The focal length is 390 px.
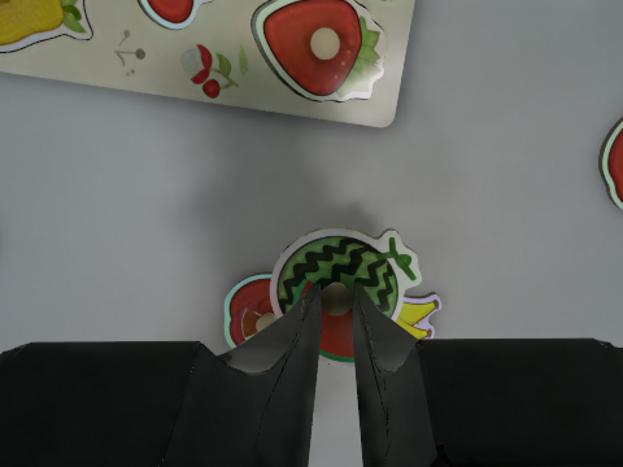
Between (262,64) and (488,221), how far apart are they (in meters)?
0.148

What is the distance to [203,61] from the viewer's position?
188mm

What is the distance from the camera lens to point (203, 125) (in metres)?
0.205

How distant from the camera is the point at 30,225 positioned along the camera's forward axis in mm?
226

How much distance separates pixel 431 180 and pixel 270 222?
93mm

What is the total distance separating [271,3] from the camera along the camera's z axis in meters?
0.181

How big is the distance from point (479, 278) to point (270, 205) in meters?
0.132

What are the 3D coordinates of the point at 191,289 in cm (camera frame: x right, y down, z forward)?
(-7.0, 3.3, 23.6)

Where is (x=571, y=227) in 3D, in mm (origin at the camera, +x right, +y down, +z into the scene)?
(154, -3, 216)

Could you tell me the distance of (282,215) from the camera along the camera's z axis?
21.9 centimetres

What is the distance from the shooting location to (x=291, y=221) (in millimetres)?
220

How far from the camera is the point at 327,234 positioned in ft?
0.490

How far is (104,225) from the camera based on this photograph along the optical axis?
225mm

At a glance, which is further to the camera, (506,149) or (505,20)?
(506,149)

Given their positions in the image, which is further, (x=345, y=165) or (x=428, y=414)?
(x=345, y=165)

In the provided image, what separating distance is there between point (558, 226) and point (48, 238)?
289 mm

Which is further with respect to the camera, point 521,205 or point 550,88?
point 521,205
